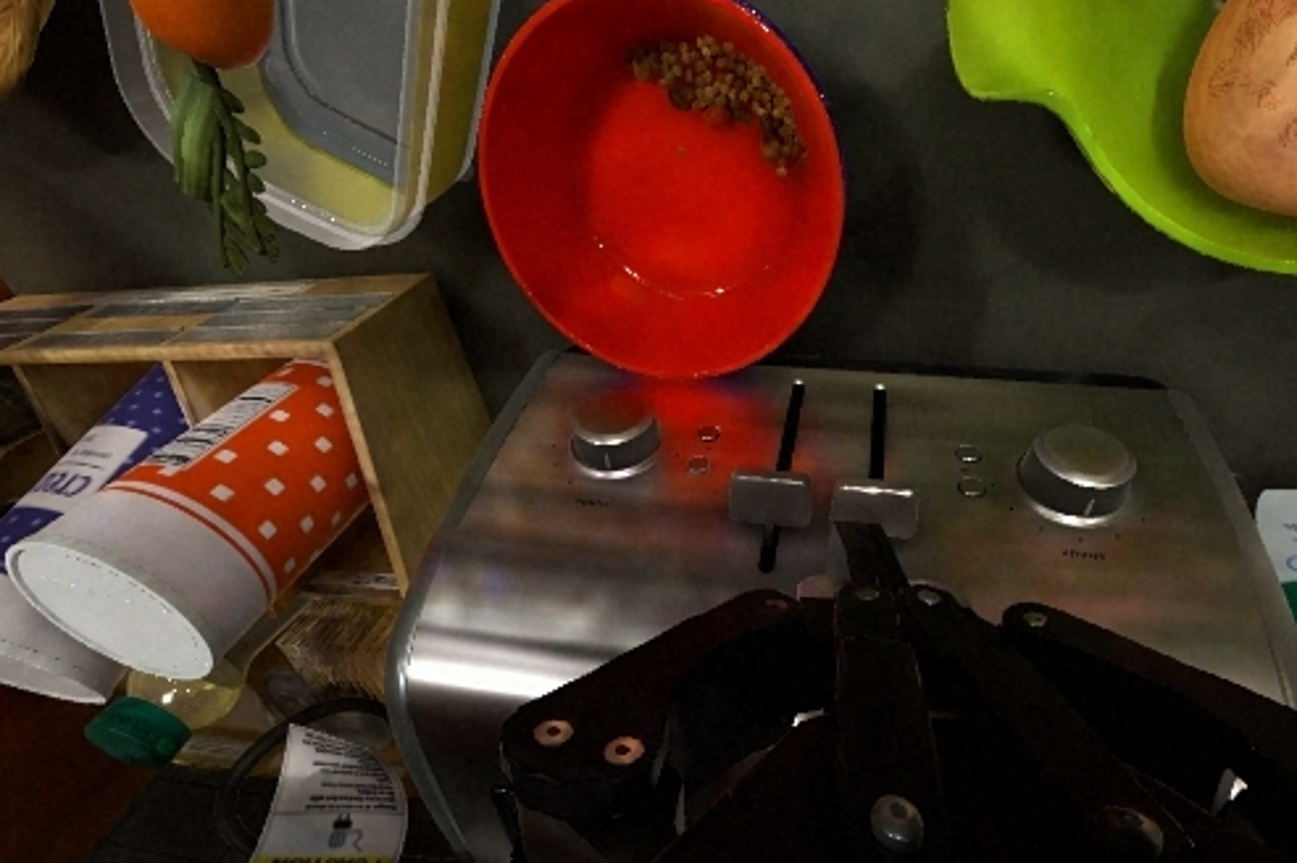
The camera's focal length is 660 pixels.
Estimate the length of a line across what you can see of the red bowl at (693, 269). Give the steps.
Real span ≈ 13.8 cm
Edge pixels: (478, 176), (841, 176)
Span in pixels = 841 - 478 = 363 px
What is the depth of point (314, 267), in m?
0.357
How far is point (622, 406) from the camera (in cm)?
25.2
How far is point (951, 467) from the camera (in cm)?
24.2
